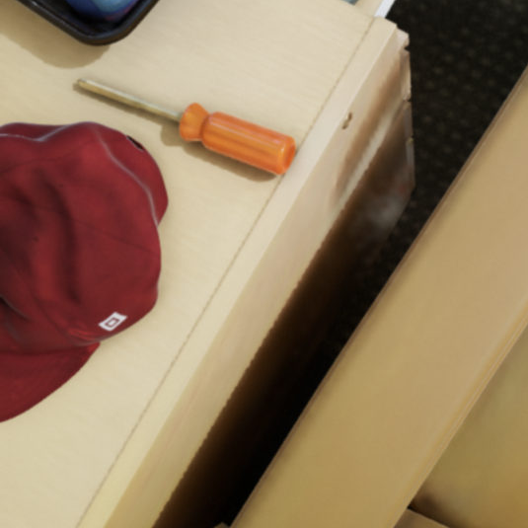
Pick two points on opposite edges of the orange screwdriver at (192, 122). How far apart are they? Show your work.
Real size ≈ 18.4 cm
Edges: (77, 81), (292, 158)
Size in the image = √((292 - 77)² + (158 - 81)²) = 228 px
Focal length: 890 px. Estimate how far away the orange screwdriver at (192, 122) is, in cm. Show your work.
Distance from the camera = focal length × real size / size in the image = 890 × 18.4 / 228 = 71.8 cm
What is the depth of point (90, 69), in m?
0.713
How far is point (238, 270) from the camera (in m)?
0.674
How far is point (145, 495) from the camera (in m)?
0.737
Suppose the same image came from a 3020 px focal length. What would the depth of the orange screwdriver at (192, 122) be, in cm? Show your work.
Distance from the camera = focal length × real size / size in the image = 3020 × 18.4 / 228 = 243.7 cm
